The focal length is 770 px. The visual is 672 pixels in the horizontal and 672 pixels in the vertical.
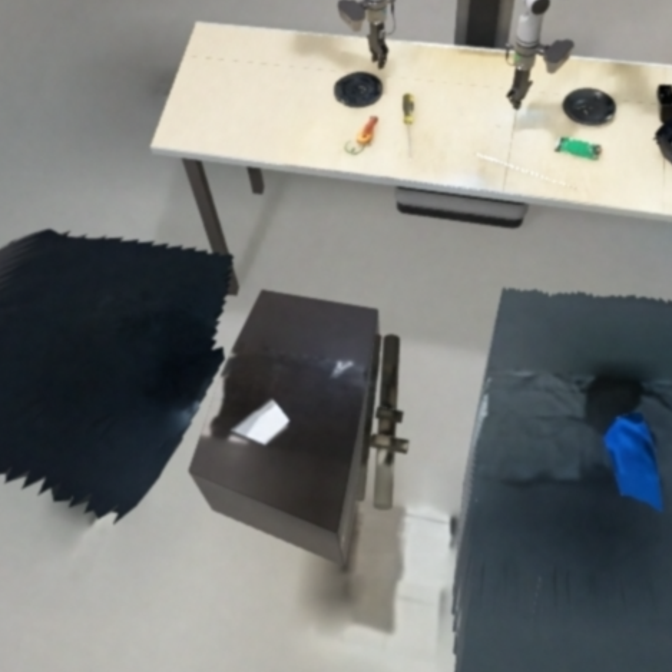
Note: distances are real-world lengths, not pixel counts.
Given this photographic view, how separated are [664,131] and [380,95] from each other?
787mm

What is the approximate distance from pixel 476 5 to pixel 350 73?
0.440 metres

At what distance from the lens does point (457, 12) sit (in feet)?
7.717

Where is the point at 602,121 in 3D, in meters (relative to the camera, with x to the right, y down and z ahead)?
(0.742, -0.599, 2.121)

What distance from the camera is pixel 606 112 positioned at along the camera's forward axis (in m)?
2.147

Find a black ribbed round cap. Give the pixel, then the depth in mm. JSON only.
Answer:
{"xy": [353, 93], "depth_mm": 2248}

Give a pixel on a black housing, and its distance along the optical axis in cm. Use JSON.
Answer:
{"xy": [665, 99], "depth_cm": 211.8}

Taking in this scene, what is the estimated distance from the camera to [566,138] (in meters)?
2.097

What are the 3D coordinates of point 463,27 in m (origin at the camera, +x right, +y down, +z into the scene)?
(0.400, -0.966, 2.389)

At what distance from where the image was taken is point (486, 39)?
2399 millimetres

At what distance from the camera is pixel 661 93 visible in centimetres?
210.8

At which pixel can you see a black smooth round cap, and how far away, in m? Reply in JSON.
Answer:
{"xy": [599, 102], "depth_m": 2.170}

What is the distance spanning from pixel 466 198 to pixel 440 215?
0.152m

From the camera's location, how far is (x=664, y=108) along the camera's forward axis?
6.742ft

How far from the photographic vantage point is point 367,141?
2.123m

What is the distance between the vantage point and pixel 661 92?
2105 millimetres
